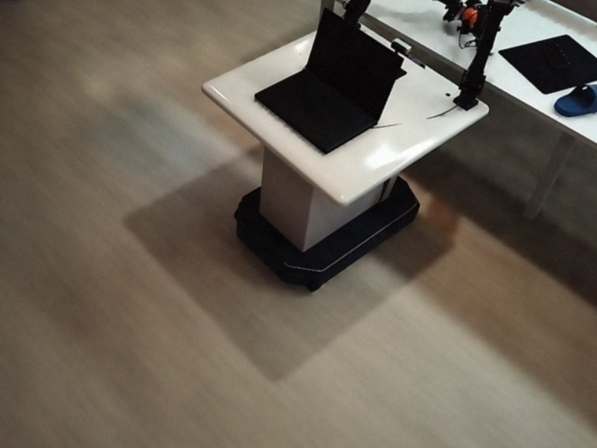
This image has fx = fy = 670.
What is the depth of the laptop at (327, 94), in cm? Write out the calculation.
True span ≈ 41.2 cm
Endpoints: (297, 132), (373, 38)
Span in the image = √((373 - 297)² + (132 - 38)²) = 121 px
Distance from the camera = focal length · true span / span in the image = 670 · 41.2 / 121 = 228.1 cm
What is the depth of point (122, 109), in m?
3.538
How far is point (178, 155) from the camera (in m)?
3.324
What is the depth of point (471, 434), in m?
2.423
